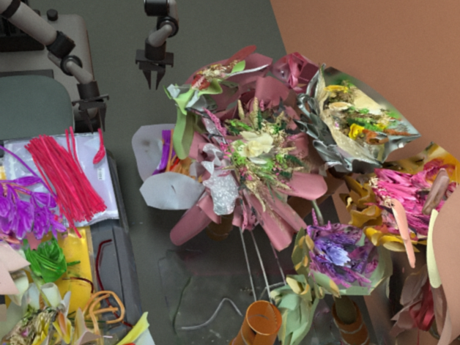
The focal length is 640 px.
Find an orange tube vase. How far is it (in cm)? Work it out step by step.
Position in the image: (255, 338)
Edges: (241, 327), (273, 344)
Size in the image = sqrt((273 - 241)**2 + (344 - 327)**2) = 36 px
Real size ~ 11.0 cm
Distance = focal length * real size / size in the image = 640 * 11.0 / 36 = 195.6 cm
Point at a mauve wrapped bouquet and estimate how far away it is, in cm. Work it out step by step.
Position in the image: (266, 146)
Edges: (247, 229), (257, 75)
Size in the image = sqrt((257 - 247)**2 + (229 - 75)**2) = 154 px
Real size ~ 45.3 cm
Distance = focal length * real size / size in the image = 640 * 45.3 / 154 = 188.3 cm
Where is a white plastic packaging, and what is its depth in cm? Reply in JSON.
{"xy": [87, 147], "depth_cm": 186.9}
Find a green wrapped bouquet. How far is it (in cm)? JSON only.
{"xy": [367, 269], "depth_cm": 175.9}
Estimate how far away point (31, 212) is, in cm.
162.6
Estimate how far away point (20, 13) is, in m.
1.678
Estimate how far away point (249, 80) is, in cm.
197.2
